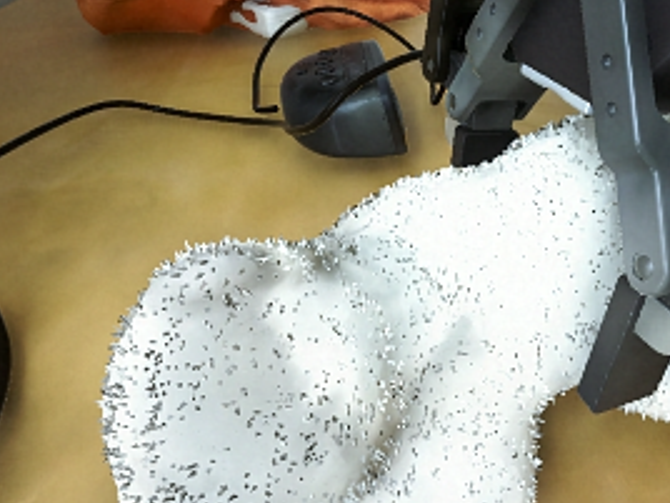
How far from the camera would you say point [616, 221] is? Tell me briefly.
=> About 113 mm.
Please determine how far apart the teddy bear located at [416, 389] and point [338, 414] are. Tell me briefly.
=> It comes to 20 mm.
distance from camera to the teddy bear located at [416, 389]? Tell me briefly.
=> I'd estimate 118 mm.
depth from camera for point [573, 381]
Tell me briefly.
=> Somewhere near 127 mm.
